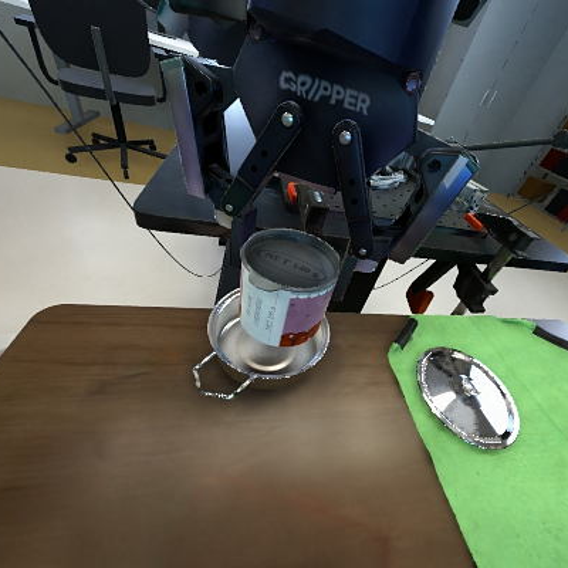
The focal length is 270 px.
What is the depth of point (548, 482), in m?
0.208
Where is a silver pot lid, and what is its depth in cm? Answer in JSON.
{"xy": [492, 425], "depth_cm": 23.0}
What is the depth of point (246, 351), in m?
0.229
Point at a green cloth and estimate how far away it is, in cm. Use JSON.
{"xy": [565, 463], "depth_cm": 22.3}
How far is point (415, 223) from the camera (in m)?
0.130
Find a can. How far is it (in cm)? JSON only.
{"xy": [280, 308], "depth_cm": 15.8}
